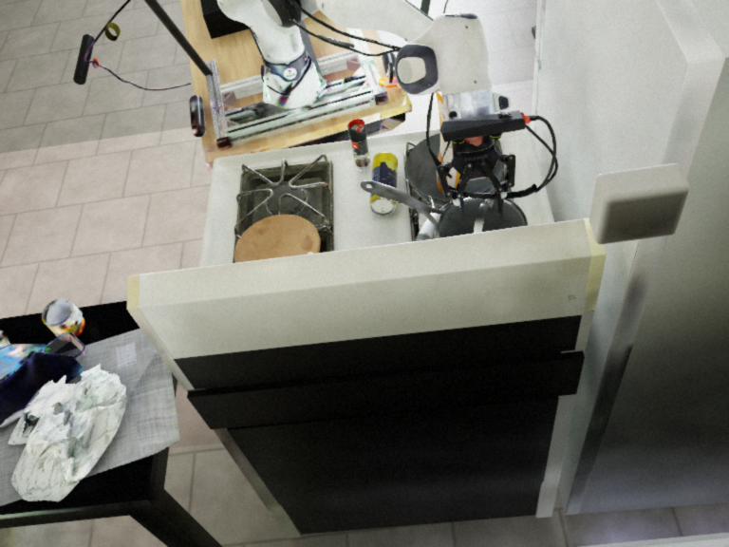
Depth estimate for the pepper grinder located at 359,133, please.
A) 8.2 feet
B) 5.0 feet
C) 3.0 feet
B) 5.0 feet
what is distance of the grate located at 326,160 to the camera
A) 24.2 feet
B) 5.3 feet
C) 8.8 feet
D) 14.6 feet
B) 5.3 feet
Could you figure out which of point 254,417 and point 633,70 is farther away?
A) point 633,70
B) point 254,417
B) point 254,417
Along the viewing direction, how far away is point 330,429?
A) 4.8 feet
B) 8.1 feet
A) 4.8 feet
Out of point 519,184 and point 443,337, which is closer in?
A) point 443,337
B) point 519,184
A) point 443,337
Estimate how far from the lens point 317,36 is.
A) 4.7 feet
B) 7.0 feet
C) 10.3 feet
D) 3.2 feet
A) 4.7 feet
